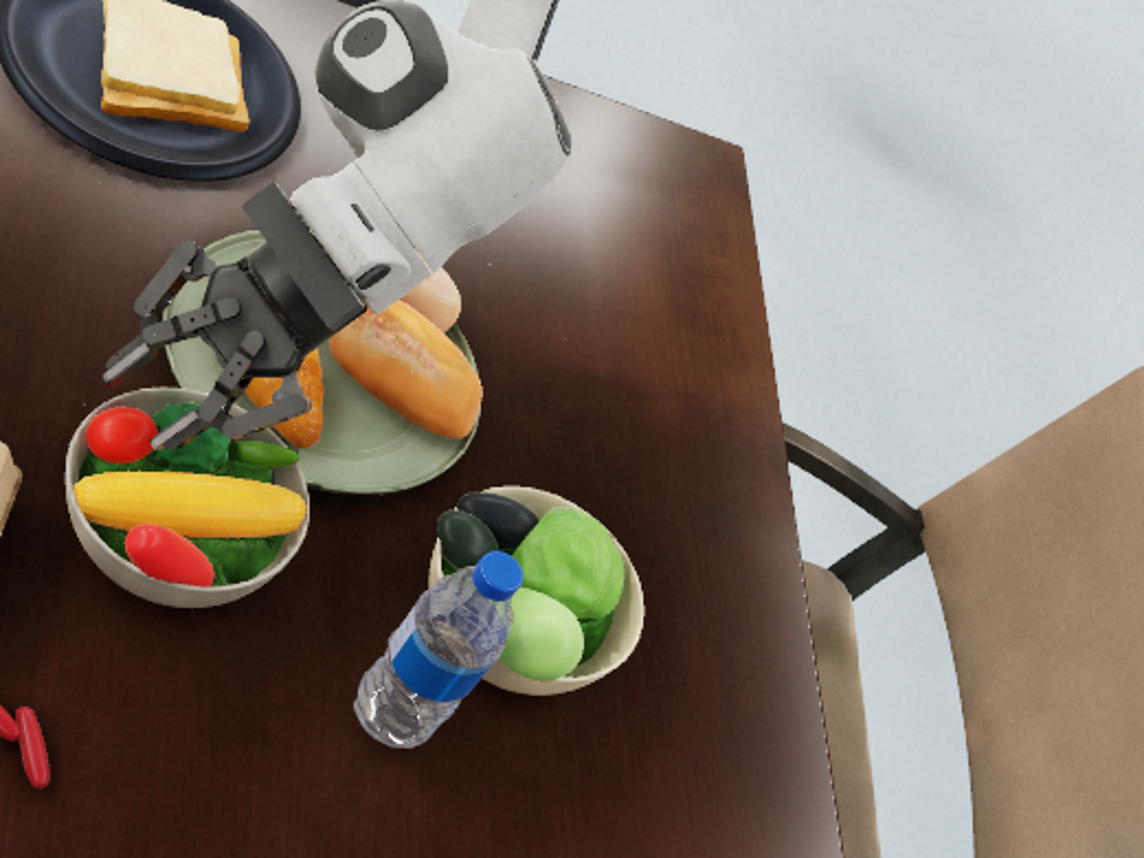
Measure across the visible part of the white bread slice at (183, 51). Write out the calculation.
Actual size ~ 11.0 cm
Edge pixels: (103, 35), (232, 61)
Size in the image = sqrt((232 - 103)**2 + (61 - 35)**2) = 132 px
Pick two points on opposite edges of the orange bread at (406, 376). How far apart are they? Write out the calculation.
Actual size ~ 7.3 cm
Edge pixels: (383, 403), (443, 335)
Size in the image = sqrt((443 - 383)**2 + (403 - 335)**2) = 91 px
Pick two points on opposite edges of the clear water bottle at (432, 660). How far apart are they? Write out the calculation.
Actual size ~ 6.4 cm
Edge pixels: (395, 629), (470, 691)
Size in the image = sqrt((470 - 395)**2 + (691 - 629)**2) = 97 px
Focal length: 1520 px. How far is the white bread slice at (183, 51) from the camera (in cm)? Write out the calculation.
Distance from the camera = focal length * actual size / size in the image = 1520 * 11.0 / 132 = 126.7 cm
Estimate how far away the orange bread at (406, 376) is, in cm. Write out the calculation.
Distance from the camera = focal length * actual size / size in the image = 1520 * 7.3 / 91 = 121.9 cm
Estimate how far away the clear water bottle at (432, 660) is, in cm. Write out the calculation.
Distance from the camera = focal length * actual size / size in the image = 1520 * 6.4 / 97 = 100.3 cm
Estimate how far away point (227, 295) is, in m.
1.001
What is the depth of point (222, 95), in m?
1.290
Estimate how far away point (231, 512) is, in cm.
103.1
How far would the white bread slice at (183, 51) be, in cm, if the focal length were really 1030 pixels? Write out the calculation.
Distance from the camera = focal length * actual size / size in the image = 1030 * 11.0 / 132 = 85.8 cm
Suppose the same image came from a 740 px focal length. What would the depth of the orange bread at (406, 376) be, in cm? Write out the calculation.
Distance from the camera = focal length * actual size / size in the image = 740 * 7.3 / 91 = 59.4 cm
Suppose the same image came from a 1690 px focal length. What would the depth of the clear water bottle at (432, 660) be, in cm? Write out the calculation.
Distance from the camera = focal length * actual size / size in the image = 1690 * 6.4 / 97 = 111.5 cm
